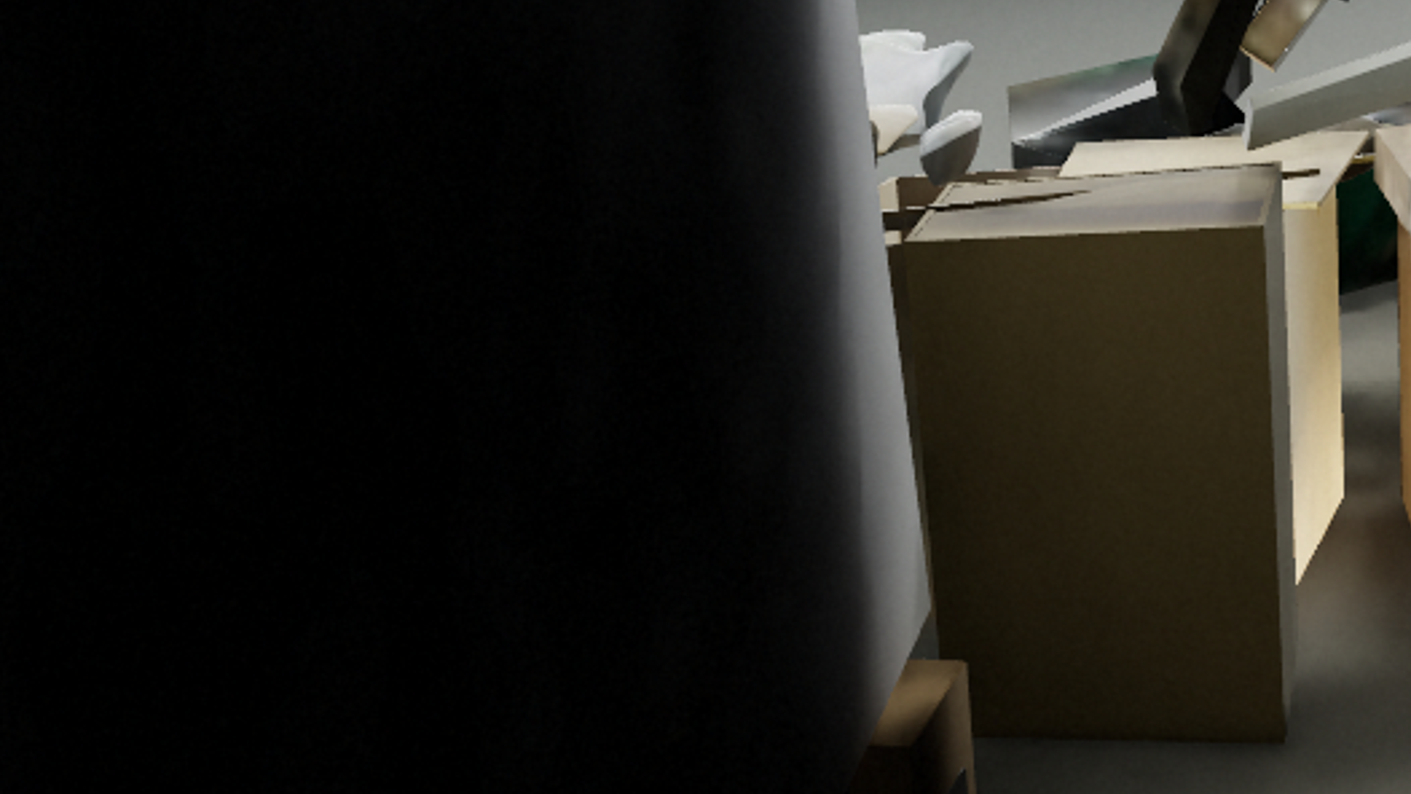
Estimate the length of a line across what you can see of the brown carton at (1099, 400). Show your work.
Real span ≈ 50.5 cm
Edge pixels: (1092, 174), (1112, 740)
Span in pixels = √((1112 − 1092)² + (740 − 174)²) = 566 px
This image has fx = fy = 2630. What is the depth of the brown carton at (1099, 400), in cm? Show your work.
Distance = focal length × real span ÷ span in pixels = 2630 × 50.5 ÷ 566 = 234.7 cm
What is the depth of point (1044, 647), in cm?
232.8
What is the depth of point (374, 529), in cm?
122.5
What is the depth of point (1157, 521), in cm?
226.1
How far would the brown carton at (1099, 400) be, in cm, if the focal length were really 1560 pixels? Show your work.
Distance = focal length × real span ÷ span in pixels = 1560 × 50.5 ÷ 566 = 139.2 cm
